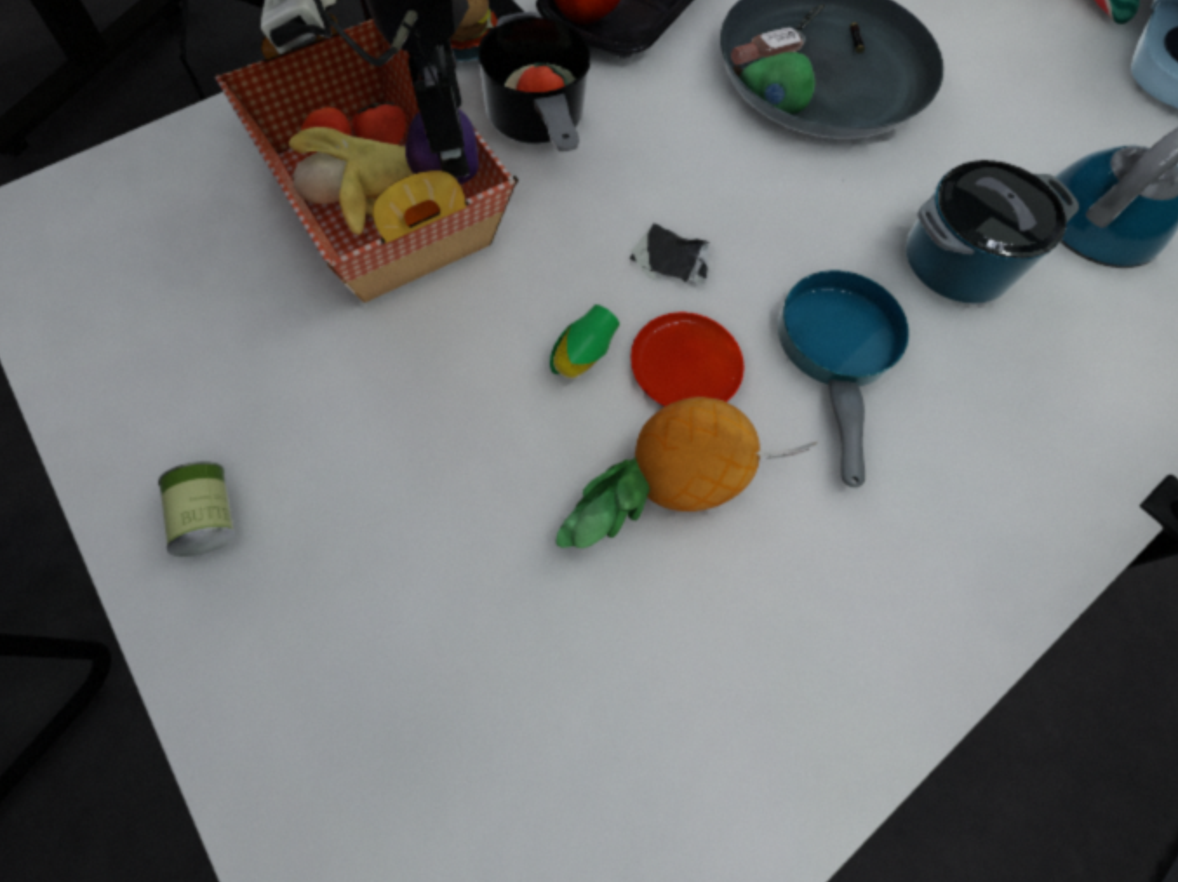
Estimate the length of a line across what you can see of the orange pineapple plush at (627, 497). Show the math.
Real size ≈ 17.8 cm
Opposite edges: (556, 544), (749, 419)
Apparent size = √((749 − 556)² + (544 − 419)²) = 230 px
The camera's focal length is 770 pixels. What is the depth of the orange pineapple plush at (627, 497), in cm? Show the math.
Distance from the camera = focal length × real size ÷ apparent size = 770 × 17.8 ÷ 230 = 59.6 cm
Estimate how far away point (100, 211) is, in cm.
77.7
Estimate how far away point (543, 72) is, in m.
0.81
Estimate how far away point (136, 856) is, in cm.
113.5
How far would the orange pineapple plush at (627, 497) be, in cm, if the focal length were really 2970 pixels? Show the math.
Distance from the camera = focal length × real size ÷ apparent size = 2970 × 17.8 ÷ 230 = 229.9 cm
